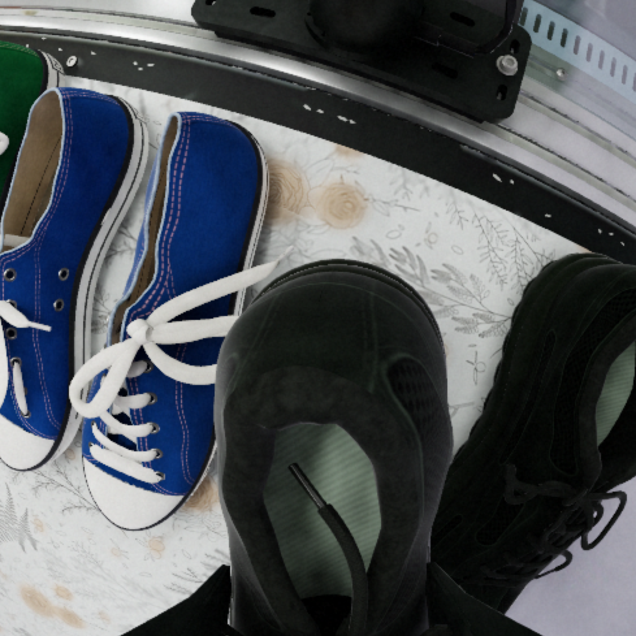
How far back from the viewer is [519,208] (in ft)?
0.808

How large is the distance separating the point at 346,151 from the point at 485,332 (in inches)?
5.39

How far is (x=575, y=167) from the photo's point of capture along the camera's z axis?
0.234 meters

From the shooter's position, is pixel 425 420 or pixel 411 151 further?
pixel 411 151

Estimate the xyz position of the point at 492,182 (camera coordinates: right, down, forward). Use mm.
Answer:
(110, -85, 245)

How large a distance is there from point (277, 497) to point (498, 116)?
8.60 inches

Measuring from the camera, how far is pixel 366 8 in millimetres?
154

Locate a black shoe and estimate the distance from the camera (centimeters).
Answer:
[293,496], 14.1 centimeters

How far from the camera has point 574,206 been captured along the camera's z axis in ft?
0.801

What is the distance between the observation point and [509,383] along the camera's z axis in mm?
228

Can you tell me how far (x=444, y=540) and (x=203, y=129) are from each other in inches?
10.04

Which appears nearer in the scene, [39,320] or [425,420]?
[425,420]

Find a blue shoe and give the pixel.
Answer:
(208, 167)

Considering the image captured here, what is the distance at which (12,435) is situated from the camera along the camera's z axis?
22.8cm

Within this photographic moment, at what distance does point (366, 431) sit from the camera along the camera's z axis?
0.072m

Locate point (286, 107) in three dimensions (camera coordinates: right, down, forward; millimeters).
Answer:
(-20, -131, 244)

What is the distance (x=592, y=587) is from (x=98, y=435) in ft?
1.200

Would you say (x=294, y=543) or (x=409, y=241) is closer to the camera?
(x=294, y=543)

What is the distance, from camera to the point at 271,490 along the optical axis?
0.459 ft
